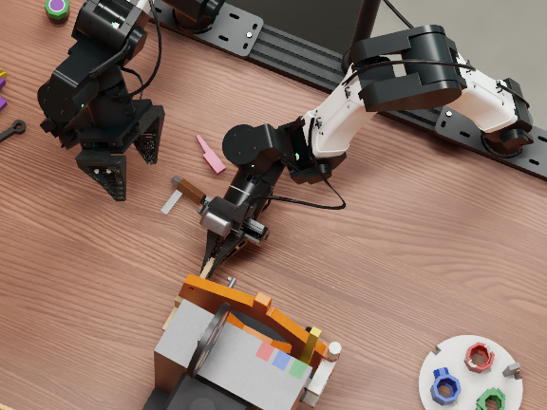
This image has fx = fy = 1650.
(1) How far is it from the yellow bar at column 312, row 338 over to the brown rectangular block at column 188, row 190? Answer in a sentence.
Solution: The segment joining the yellow bar at column 312, row 338 and the brown rectangular block at column 188, row 190 has a length of 42 cm.
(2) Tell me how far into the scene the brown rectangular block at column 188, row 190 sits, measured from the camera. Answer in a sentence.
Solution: Measured from the camera, the brown rectangular block at column 188, row 190 is 241 cm away.
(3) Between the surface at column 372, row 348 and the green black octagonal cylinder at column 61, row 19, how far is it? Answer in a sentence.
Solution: The distance separating the green black octagonal cylinder at column 61, row 19 and the surface at column 372, row 348 is roughly 67 cm.
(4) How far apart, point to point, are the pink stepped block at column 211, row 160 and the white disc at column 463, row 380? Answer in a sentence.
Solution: The distance separating the pink stepped block at column 211, row 160 and the white disc at column 463, row 380 is roughly 49 cm.
